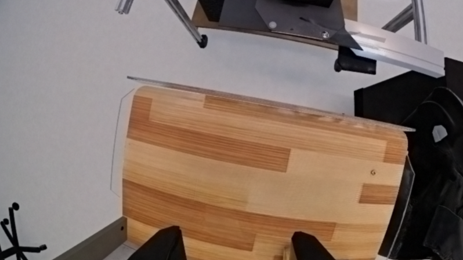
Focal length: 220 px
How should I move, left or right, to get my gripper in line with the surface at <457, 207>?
right
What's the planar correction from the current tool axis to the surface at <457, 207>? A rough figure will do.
right: 38 centimetres / down: 12 centimetres
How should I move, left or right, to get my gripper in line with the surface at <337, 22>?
right
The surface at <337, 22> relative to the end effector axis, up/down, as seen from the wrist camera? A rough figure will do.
up: 17 centimetres
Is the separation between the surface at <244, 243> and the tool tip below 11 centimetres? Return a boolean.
false
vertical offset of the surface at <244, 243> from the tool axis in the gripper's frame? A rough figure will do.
down: 12 centimetres
